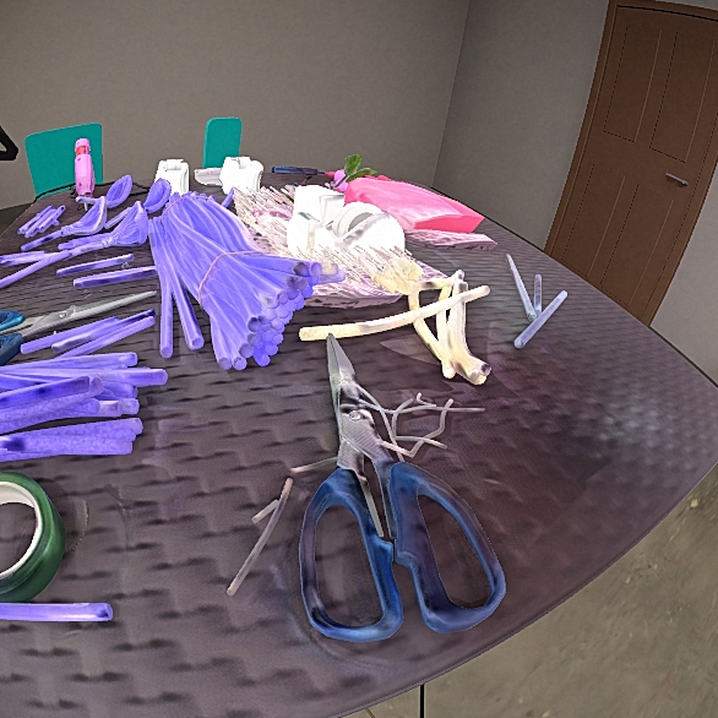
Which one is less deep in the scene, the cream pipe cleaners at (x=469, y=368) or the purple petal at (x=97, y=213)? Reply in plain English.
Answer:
Checking the cream pipe cleaners at (x=469, y=368) against the purple petal at (x=97, y=213), the one with less depth is the cream pipe cleaners.
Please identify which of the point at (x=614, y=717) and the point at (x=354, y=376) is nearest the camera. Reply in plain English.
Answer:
Of the point at (x=614, y=717) and the point at (x=354, y=376), nearest the camera position is the point at (x=354, y=376).
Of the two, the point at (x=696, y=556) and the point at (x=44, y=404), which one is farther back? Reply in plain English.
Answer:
As for the point at (x=696, y=556) and the point at (x=44, y=404), the farther away is the point at (x=696, y=556).
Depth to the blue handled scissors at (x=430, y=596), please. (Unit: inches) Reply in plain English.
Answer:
The distance from the camera to the blue handled scissors at (x=430, y=596) is 4.8 inches.
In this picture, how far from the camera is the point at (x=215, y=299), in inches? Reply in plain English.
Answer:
In this image, the depth of the point at (x=215, y=299) is roughly 9.4 inches.
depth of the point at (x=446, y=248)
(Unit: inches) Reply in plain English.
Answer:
The distance between the lens and the point at (x=446, y=248) is 17.3 inches.
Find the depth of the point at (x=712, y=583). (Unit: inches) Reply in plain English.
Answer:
The camera sees the point at (x=712, y=583) at a depth of 30.9 inches.
